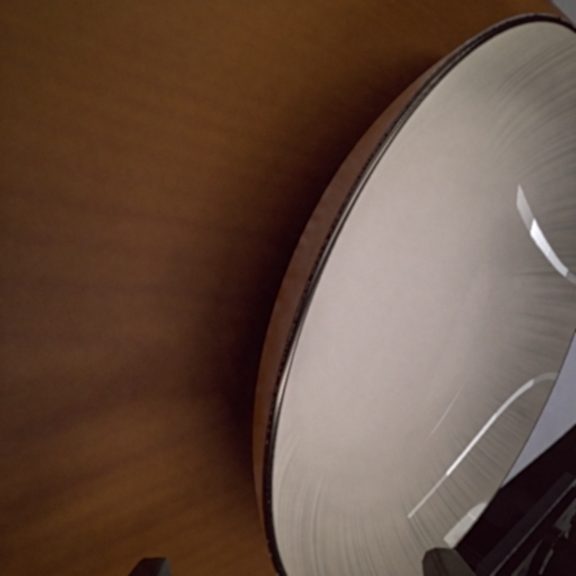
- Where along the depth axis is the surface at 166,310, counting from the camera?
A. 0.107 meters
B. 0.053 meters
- A
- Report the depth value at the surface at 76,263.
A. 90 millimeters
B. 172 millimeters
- A
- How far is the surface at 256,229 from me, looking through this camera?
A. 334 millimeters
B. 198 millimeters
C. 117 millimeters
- C
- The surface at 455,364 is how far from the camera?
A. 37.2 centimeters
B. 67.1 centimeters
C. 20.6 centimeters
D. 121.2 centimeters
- C
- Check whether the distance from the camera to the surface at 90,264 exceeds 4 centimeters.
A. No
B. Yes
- B
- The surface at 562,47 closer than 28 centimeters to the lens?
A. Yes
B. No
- A
